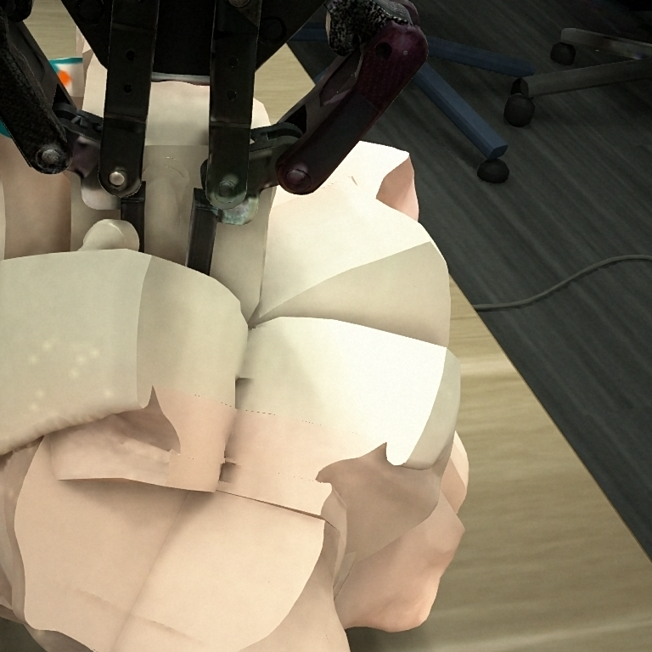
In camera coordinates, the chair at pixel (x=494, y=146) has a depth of 236 cm.
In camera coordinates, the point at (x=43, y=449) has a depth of 37 cm.
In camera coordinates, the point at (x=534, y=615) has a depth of 54 cm.
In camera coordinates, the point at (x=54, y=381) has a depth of 36 cm.
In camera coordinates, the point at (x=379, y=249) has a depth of 43 cm.
